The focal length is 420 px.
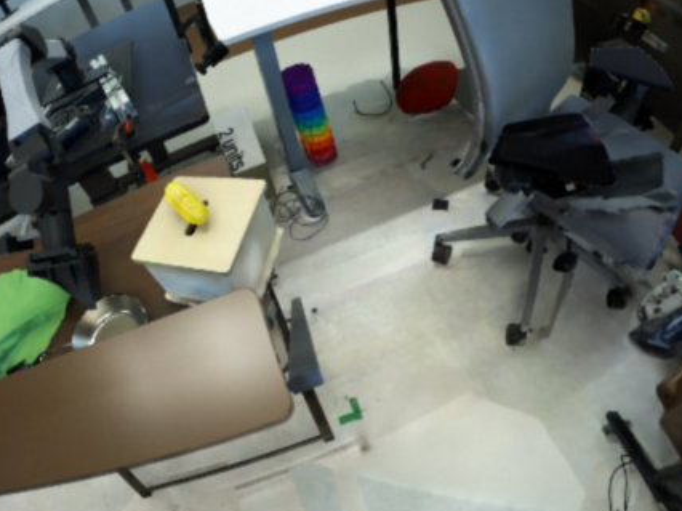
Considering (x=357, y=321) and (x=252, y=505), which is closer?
(x=252, y=505)

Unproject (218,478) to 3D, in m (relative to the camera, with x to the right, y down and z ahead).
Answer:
(-0.345, 0.641, 1.066)

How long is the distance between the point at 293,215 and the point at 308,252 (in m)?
0.178

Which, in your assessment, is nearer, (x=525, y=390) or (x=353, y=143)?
(x=525, y=390)

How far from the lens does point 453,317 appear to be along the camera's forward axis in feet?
4.159

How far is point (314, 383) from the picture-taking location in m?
0.373

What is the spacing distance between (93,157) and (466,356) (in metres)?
1.105

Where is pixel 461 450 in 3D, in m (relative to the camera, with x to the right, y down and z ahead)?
(0.334, 0.530, 1.042)

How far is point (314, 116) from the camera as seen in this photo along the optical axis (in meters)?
1.501

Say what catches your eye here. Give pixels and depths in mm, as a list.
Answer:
- yellow corn (184, 207): 499 mm

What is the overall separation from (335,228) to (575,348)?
35.98 inches

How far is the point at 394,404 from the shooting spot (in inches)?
44.97

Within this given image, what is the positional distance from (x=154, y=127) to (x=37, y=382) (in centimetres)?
56.9

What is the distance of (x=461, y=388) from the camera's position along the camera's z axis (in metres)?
1.142

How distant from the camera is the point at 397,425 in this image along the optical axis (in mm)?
1107

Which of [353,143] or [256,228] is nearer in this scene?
[256,228]

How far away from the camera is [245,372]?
15.13 inches

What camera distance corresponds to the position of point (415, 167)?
1640 millimetres
